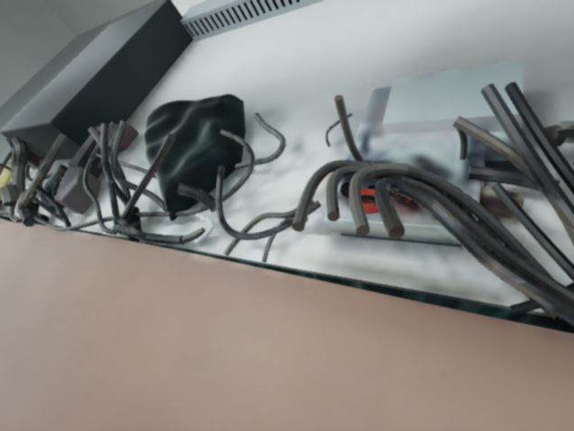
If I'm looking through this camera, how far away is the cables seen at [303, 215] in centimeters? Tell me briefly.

Somewhere near 16.4cm.

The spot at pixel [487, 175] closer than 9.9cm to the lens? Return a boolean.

false

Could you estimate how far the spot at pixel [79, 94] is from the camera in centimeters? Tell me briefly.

Estimated at 50.6cm.

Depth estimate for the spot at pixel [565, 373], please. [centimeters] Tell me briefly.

Estimated at 13.2cm.

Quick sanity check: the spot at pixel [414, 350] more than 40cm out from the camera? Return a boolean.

false

